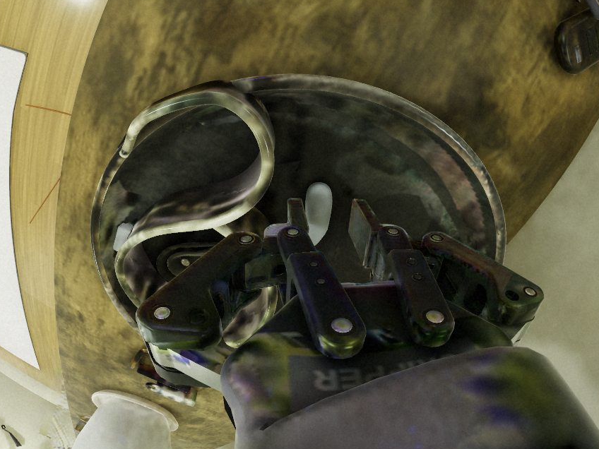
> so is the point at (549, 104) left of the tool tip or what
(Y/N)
N
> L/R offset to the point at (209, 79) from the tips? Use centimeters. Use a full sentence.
The lateral offset of the point at (209, 79) from the gripper fingertips is 6.4 cm left.
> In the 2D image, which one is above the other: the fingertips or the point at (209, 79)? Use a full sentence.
In the 2D image, the point at (209, 79) is above the fingertips.
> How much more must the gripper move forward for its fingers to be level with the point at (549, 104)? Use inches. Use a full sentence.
In the gripper's forward direction, the gap from the tips to the point at (549, 104) measures 0.5 in.
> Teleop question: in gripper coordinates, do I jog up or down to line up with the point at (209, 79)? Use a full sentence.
In gripper coordinates, the vertical direction toward the point at (209, 79) is up.
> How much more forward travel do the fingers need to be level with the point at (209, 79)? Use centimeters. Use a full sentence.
Depth-wise, along the approach, the point at (209, 79) lies in front of the fingers by 2.2 cm.
